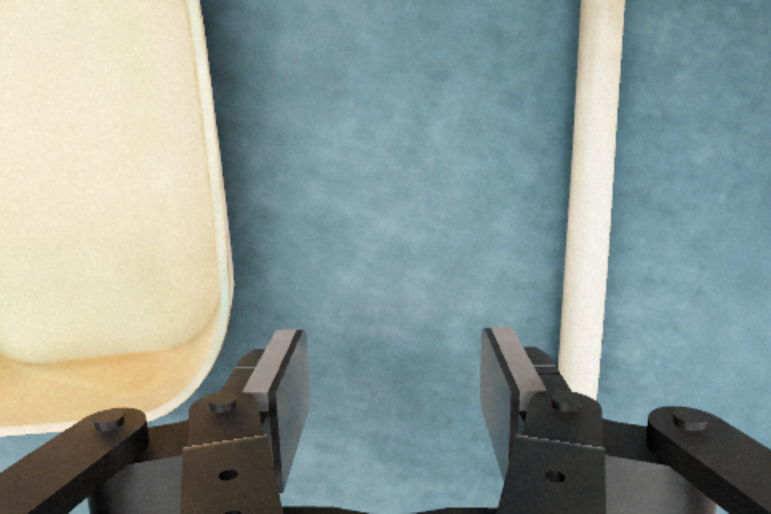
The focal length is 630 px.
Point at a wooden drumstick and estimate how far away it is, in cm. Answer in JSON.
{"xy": [587, 140], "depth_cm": 22.7}
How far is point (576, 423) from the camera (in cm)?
10.2
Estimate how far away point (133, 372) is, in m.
0.22
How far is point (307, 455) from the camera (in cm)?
25.3
